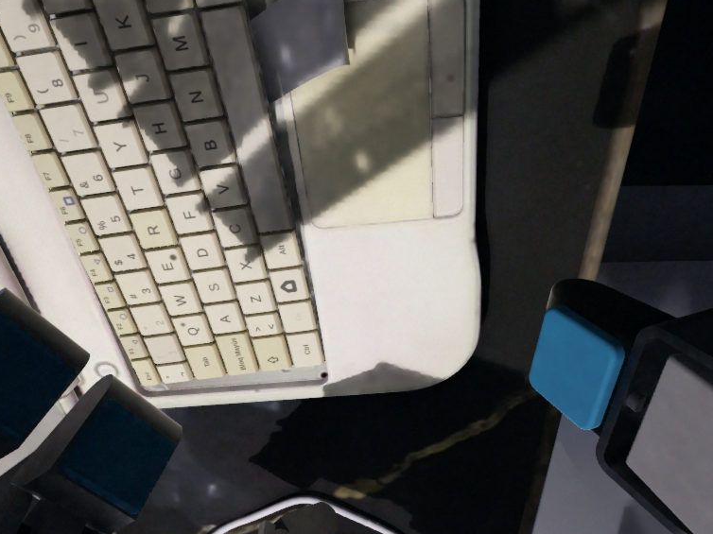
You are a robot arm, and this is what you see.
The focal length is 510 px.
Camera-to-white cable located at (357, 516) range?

Approx. 329 millimetres

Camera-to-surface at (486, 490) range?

Approx. 319 millimetres

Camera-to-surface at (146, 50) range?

Approx. 170 millimetres

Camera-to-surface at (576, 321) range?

Approx. 102 millimetres

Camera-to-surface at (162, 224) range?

Approx. 203 millimetres

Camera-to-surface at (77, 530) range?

Approx. 117 millimetres

